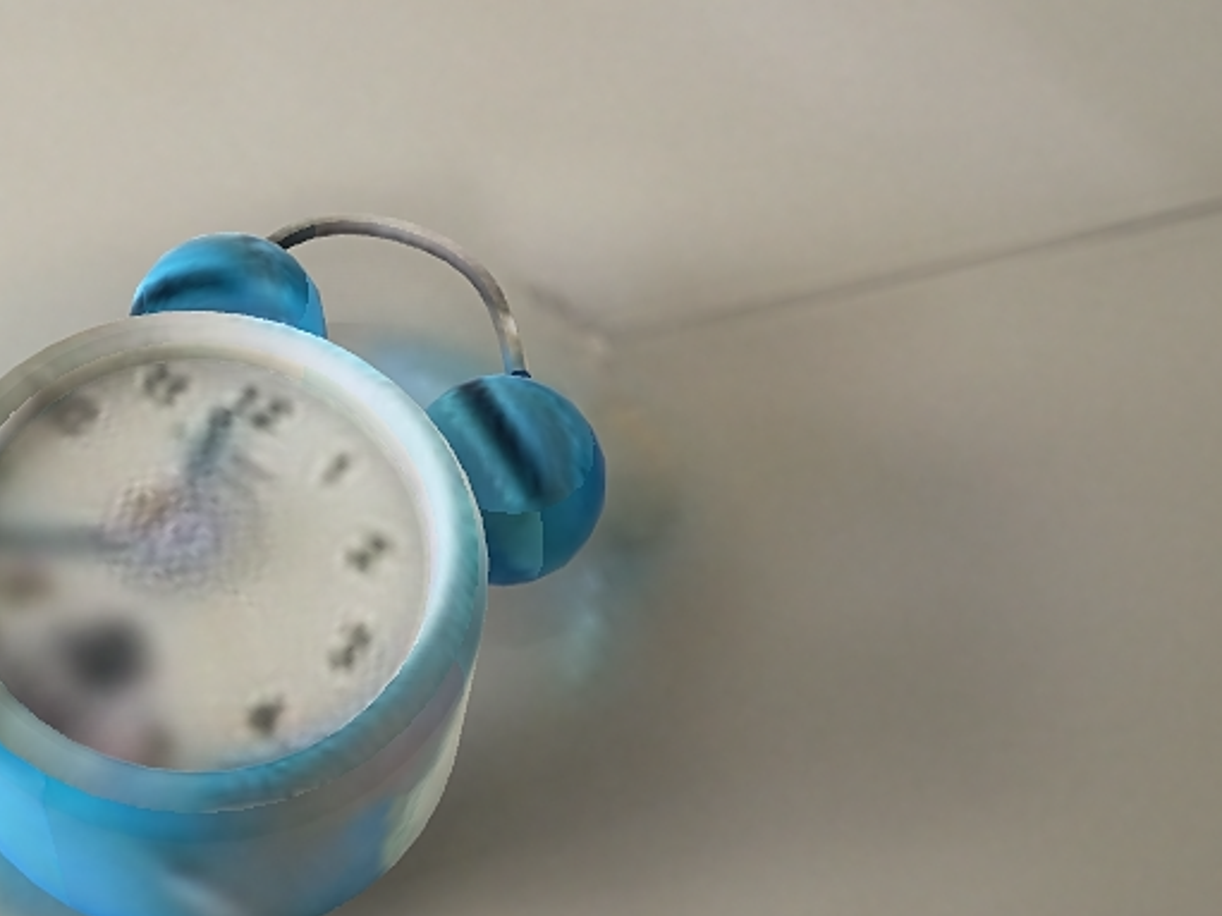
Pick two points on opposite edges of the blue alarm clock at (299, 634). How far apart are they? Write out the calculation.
True span ≈ 10.5 cm
Endpoints: (74, 334), (432, 812)
Span in pixels = √((432 − 74)² + (812 − 334)²) = 597 px
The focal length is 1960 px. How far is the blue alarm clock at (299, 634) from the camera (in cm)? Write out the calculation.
Depth = focal length × true span / span in pixels = 1960 × 10.5 / 597 = 34.5 cm
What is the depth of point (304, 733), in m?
0.313
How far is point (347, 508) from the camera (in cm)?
34.1
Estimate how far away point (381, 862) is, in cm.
33.6
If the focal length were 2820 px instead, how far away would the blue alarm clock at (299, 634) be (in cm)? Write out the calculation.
Depth = focal length × true span / span in pixels = 2820 × 10.5 / 597 = 49.6 cm
